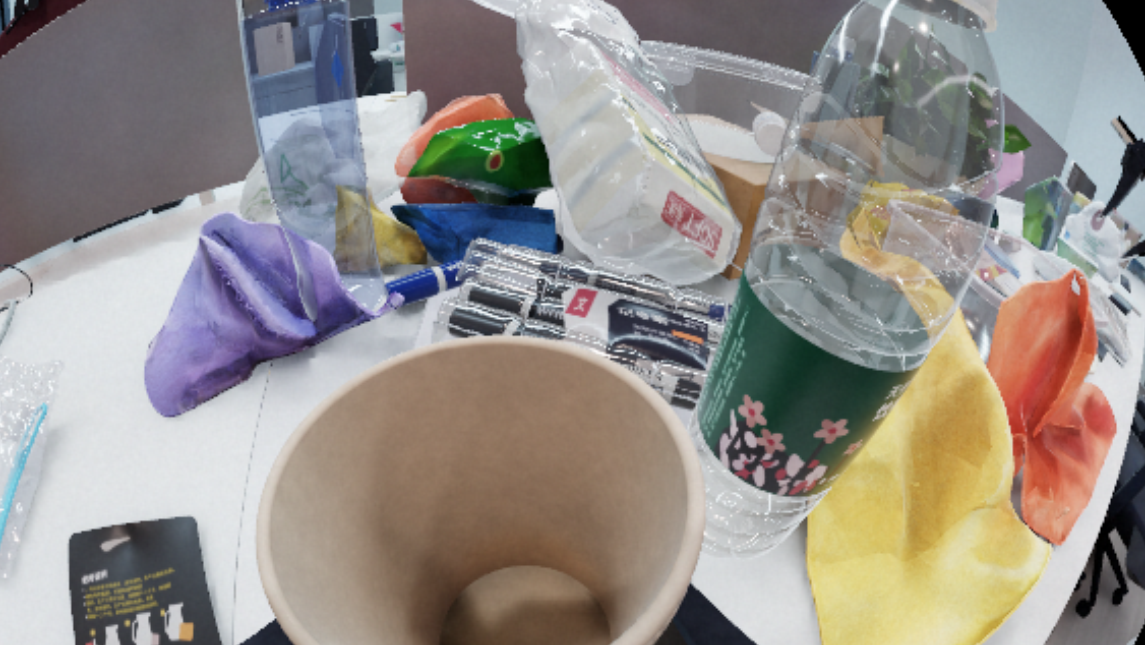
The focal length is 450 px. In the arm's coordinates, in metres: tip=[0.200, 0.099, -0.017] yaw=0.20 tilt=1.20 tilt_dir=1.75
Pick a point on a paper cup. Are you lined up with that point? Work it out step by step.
Paper cup: pixel (436, 568)
Where the gripper would land if lowered straight down: (512, 601)
Error right in the picture: about -0.022 m
Error up in the picture: about 0.003 m
Picture right, in the arm's axes = (cos(yaw), sin(yaw)) = (cos(0.20), sin(0.20)) = (0.980, 0.199)
Picture up, in the arm's axes = (-sin(yaw), cos(yaw)) = (-0.199, 0.980)
Move = error right * picture right + error up * picture up = -0.022 * (0.980, 0.199) + 0.003 * (-0.199, 0.980) = (-0.022, -0.001) m
New position = tip + move = (0.200, 0.099) + (-0.022, -0.001) = (0.178, 0.098) m
Distance to move = sqrt((-0.022)^2 + (-0.001)^2) = 0.022 m
Lined up (within 0.02 m)? 0.022 >= 0.02, so no
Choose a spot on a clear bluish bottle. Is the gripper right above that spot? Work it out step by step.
Clear bluish bottle: pixel (308, 70)
Where the gripper would land if lowered straight down: (512, 601)
Error right in the picture: about -0.110 m
Error up in the picture: about 0.181 m
Picture right, in the arm's axes = (cos(yaw), sin(yaw)) = (cos(0.20), sin(0.20)) = (0.980, 0.199)
Picture up, in the arm's axes = (-sin(yaw), cos(yaw)) = (-0.199, 0.980)
Move = error right * picture right + error up * picture up = -0.110 * (0.980, 0.199) + 0.181 * (-0.199, 0.980) = (-0.144, 0.155) m
New position = tip + move = (0.200, 0.099) + (-0.144, 0.155) = (0.056, 0.254) m
Distance to move = sqrt((-0.144)^2 + 0.155^2) = 0.212 m
Lined up (within 0.02 m)? 0.212 >= 0.02, so no
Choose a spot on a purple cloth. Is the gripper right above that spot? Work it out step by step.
Purple cloth: pixel (196, 338)
Where the gripper would land if lowered straight down: (512, 601)
Error right in the picture: about -0.226 m
Error up in the picture: about 0.148 m
Picture right, in the arm's axes = (cos(yaw), sin(yaw)) = (cos(0.20), sin(0.20)) = (0.980, 0.199)
Picture up, in the arm's axes = (-sin(yaw), cos(yaw)) = (-0.199, 0.980)
Move = error right * picture right + error up * picture up = -0.226 * (0.980, 0.199) + 0.148 * (-0.199, 0.980) = (-0.251, 0.100) m
New position = tip + move = (0.200, 0.099) + (-0.251, 0.100) = (-0.051, 0.199) m
Distance to move = sqrt((-0.251)^2 + 0.100^2) = 0.270 m
Lined up (within 0.02 m)? 0.270 >= 0.02, so no
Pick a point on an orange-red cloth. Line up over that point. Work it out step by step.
Orange-red cloth: pixel (1036, 320)
Where the gripper would land if lowered straight down: (512, 601)
Error right in the picture: about 0.293 m
Error up in the picture: about 0.075 m
Picture right, in the arm's axes = (cos(yaw), sin(yaw)) = (cos(0.20), sin(0.20)) = (0.980, 0.199)
Picture up, in the arm's axes = (-sin(yaw), cos(yaw)) = (-0.199, 0.980)
Move = error right * picture right + error up * picture up = 0.293 * (0.980, 0.199) + 0.075 * (-0.199, 0.980) = (0.272, 0.132) m
New position = tip + move = (0.200, 0.099) + (0.272, 0.132) = (0.472, 0.231) m
Distance to move = sqrt(0.272^2 + 0.132^2) = 0.302 m
Already lined up (within 0.02 m)? 0.302 >= 0.02, so no
